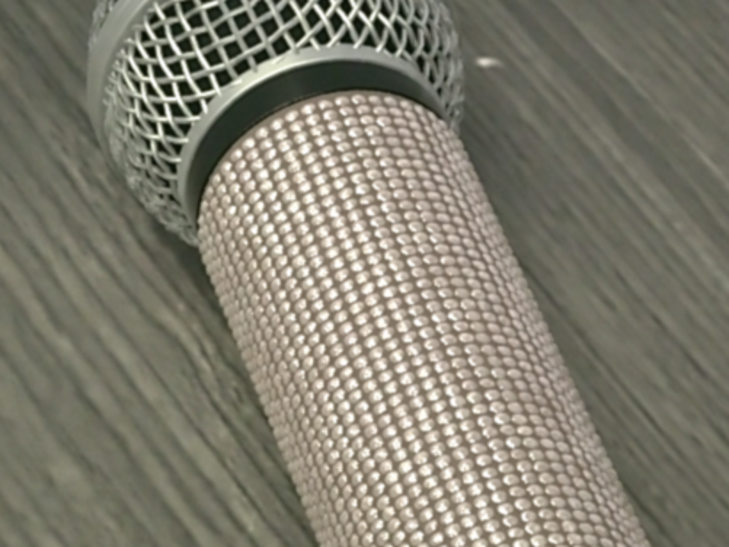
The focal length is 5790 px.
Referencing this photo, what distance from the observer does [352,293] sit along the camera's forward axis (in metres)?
0.737

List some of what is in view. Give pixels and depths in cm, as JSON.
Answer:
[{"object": "glittery cylinder", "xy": [262, 31], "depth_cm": 77.2}]

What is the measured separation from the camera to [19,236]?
0.819 meters

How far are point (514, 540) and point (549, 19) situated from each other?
0.162 m

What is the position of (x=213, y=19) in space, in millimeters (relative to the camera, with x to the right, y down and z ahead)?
(-20, -34, 776)

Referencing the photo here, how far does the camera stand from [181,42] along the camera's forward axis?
2.552 ft

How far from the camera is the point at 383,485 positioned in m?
0.715

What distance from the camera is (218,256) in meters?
0.765

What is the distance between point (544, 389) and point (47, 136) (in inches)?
5.27

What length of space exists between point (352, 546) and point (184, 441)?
7.0 centimetres

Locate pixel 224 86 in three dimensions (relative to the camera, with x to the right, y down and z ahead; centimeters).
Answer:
(-1.9, -2.5, 77.4)

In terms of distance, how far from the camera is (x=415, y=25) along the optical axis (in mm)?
784

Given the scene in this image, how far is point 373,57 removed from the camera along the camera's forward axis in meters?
0.774

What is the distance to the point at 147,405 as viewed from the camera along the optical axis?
788mm
